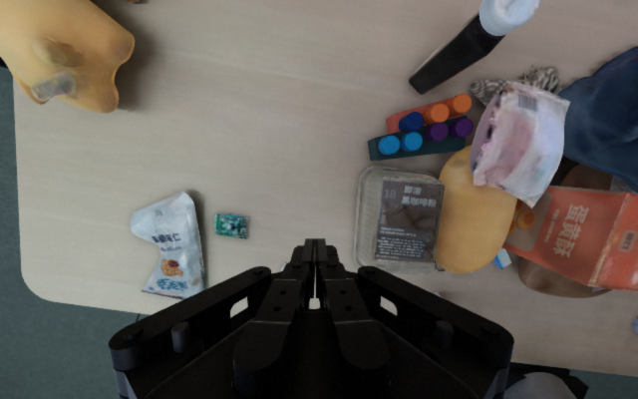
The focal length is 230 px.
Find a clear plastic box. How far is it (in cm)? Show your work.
Position in the image: (394, 202)
Edge pixels: (355, 215), (439, 226)
Apparent span = sqrt((439 - 355)**2 + (226 - 215)**2) = 85 px
Physical span ~ 12.4 cm
Distance from the camera = focal length * physical span / apparent span = 230 * 12.4 / 85 = 33.6 cm
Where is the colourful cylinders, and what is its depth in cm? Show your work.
Position in the image: (427, 121)
Edge pixels: (417, 107), (423, 155)
Apparent span = sqrt((423 - 417)**2 + (155 - 107)**2) = 48 px
Physical span ~ 6.8 cm
Distance from the camera = focal length * physical span / apparent span = 230 * 6.8 / 48 = 32.6 cm
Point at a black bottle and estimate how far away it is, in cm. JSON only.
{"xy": [463, 49], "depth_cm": 23.1}
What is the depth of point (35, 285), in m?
0.39
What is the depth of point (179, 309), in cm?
8.2
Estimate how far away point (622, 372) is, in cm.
44.2
